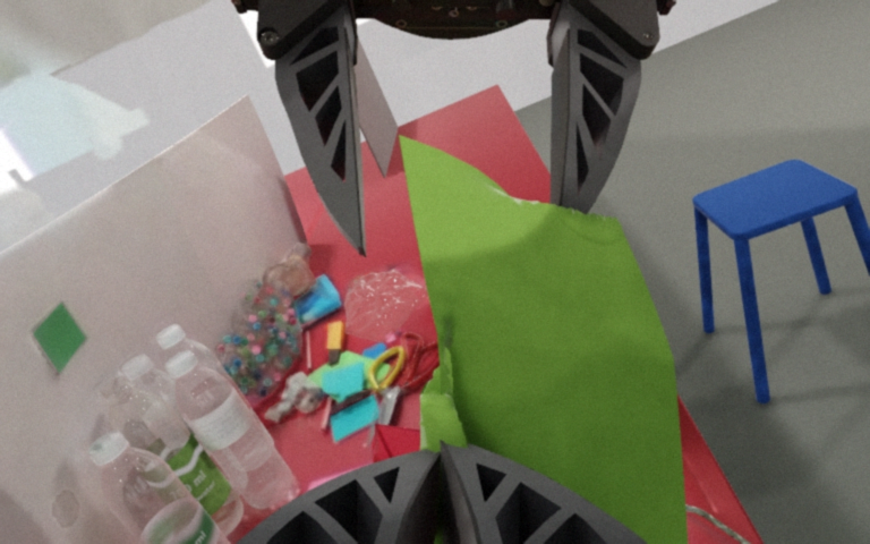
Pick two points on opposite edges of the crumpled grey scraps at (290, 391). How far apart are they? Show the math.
Physical span ~ 9.3 cm
Endpoints: (265, 418), (306, 376)
Apparent span = sqrt((306 - 265)**2 + (418 - 376)**2) = 59 px
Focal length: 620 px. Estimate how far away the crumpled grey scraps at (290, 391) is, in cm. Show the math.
Depth = focal length * physical span / apparent span = 620 * 9.3 / 59 = 97.7 cm
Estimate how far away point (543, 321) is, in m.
0.148
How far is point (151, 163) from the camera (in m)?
0.947
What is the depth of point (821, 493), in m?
1.280
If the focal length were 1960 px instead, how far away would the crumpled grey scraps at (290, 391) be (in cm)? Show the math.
Depth = focal length * physical span / apparent span = 1960 * 9.3 / 59 = 308.9 cm
